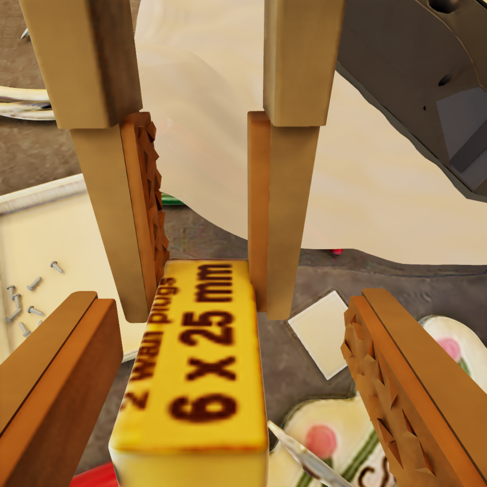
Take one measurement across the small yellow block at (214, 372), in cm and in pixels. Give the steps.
True size ≈ 1.7 cm
Edge pixels: (131, 372), (262, 372)
Size in the image = 262 - 131 = 131 px
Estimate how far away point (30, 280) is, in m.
0.211
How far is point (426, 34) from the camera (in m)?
0.207
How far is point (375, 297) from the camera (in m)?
0.060
